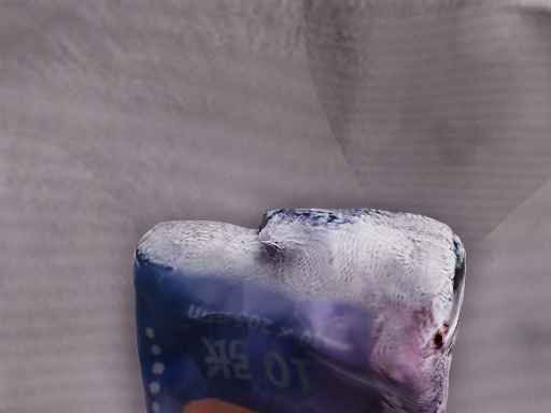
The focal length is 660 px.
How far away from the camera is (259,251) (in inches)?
4.42

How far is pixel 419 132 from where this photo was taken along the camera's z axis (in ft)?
0.346

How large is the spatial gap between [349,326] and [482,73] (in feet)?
0.145

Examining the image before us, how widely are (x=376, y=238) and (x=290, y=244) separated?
0.014 meters

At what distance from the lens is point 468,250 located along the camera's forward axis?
112 mm

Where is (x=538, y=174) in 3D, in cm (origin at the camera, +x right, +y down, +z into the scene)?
(4.3, -0.5, 10.6)

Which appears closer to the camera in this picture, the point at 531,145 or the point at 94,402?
the point at 531,145

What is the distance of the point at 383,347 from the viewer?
0.099 metres

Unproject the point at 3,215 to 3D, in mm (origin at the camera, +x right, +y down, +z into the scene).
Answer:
(-49, 2, 119)

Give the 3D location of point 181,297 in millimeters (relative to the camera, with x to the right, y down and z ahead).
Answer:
(-16, 15, 110)

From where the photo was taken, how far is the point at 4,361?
0.126 metres

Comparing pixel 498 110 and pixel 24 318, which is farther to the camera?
pixel 24 318

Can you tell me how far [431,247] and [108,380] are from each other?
0.069m

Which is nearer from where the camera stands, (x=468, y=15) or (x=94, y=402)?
(x=468, y=15)

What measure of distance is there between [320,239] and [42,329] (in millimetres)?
57

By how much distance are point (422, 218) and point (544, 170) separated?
0.021 metres

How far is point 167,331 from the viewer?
11.3 cm

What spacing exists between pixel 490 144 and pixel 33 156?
7.8 centimetres

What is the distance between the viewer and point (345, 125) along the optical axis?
0.355 feet

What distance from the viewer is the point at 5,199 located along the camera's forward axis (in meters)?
0.118

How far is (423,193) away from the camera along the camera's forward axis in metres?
0.110
